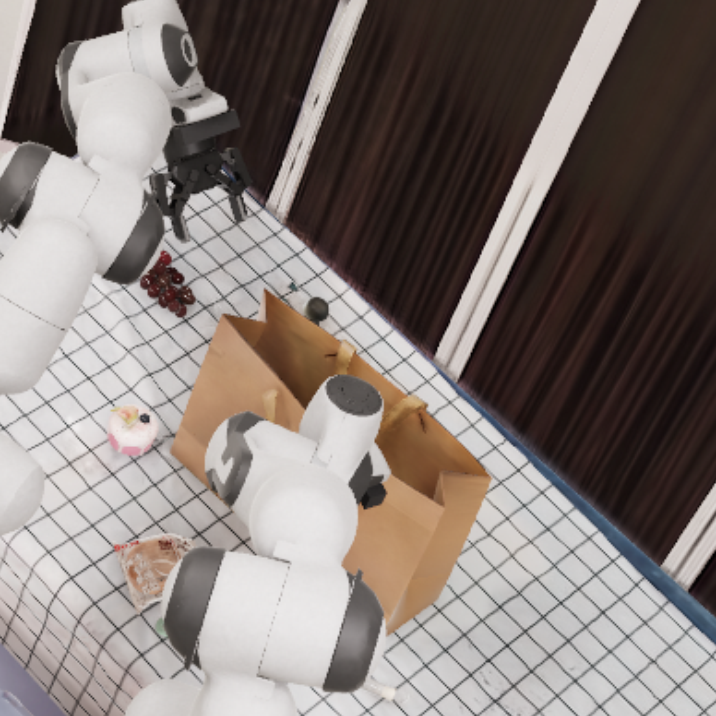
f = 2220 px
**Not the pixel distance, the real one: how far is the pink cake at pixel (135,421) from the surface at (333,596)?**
0.97 m

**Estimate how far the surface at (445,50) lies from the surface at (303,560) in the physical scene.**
1.40 m

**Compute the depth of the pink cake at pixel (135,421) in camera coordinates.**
3.07 m

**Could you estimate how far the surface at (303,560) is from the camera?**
2.18 m

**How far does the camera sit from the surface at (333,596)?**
2.14 m

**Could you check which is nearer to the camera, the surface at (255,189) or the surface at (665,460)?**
the surface at (665,460)

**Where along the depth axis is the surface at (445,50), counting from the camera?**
3.40 m

